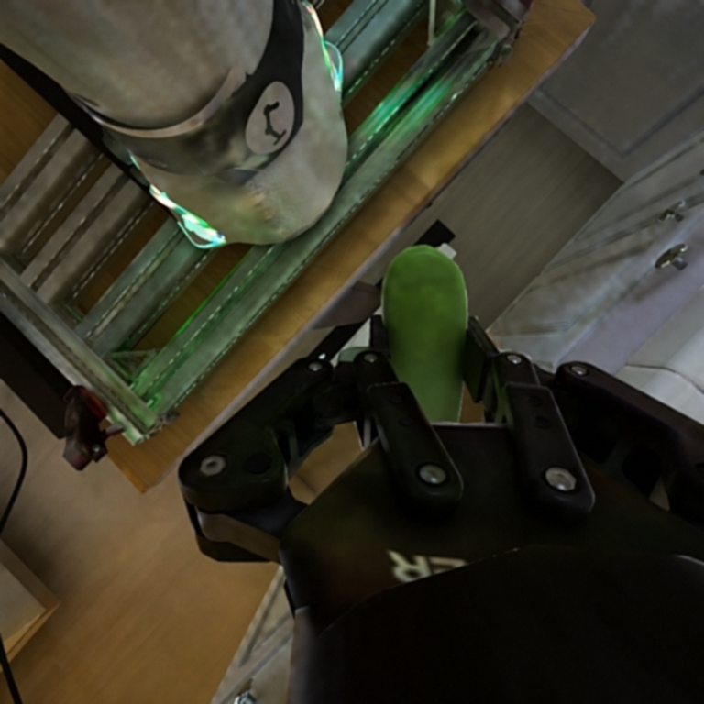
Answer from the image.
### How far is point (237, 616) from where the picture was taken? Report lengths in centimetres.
128.8

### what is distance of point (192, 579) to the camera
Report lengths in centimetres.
130.3

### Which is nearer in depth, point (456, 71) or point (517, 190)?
point (456, 71)

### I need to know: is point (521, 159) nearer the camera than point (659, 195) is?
nope

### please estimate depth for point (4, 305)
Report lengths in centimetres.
36.2

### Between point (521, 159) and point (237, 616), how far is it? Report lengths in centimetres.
171.8

